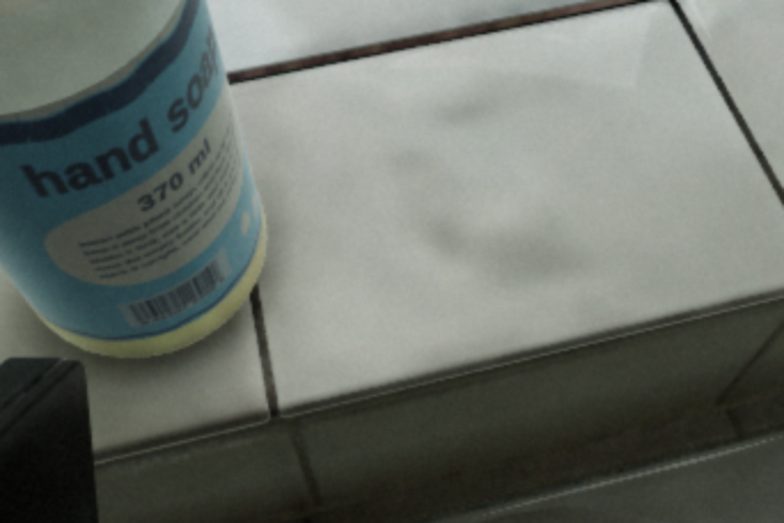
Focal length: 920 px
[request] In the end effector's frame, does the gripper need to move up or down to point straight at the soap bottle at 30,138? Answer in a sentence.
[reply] For pointing at the soap bottle at 30,138, the required vertical shift in the gripper's own frame is up.
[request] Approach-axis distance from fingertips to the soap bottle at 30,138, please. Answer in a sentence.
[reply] Ignoring sideways offset, the soap bottle at 30,138 is ahead of the fingertips along the approach axis by 6.2cm.
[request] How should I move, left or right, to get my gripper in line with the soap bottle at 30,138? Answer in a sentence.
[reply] The soap bottle at 30,138 is positioned to the gripper's left.
